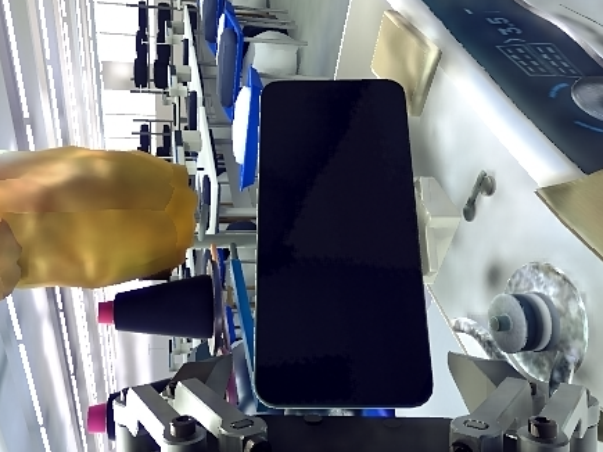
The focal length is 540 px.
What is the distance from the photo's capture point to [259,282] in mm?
237

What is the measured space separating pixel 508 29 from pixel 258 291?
190mm

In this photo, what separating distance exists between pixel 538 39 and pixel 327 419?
0.759 feet

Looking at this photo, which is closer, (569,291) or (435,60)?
(569,291)

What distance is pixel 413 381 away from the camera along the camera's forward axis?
0.726ft

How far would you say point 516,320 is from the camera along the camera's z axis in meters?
0.188

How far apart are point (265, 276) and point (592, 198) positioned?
5.10 inches

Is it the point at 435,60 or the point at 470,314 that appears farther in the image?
the point at 435,60

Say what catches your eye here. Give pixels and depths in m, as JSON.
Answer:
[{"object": "dark rectangular slab", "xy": [333, 289], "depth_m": 0.236}]

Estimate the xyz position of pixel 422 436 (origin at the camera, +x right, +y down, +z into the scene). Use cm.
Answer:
(2.9, 5.0, 12.9)

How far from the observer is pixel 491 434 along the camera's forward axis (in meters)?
0.115

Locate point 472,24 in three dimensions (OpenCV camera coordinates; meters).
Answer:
(0.090, -0.107, 0.289)

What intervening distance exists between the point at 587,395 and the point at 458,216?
0.110 metres

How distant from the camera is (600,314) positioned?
0.173m

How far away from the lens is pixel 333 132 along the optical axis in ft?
0.872

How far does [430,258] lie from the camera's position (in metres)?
0.240

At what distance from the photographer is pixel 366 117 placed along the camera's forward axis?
0.269 meters

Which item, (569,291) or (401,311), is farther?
(401,311)
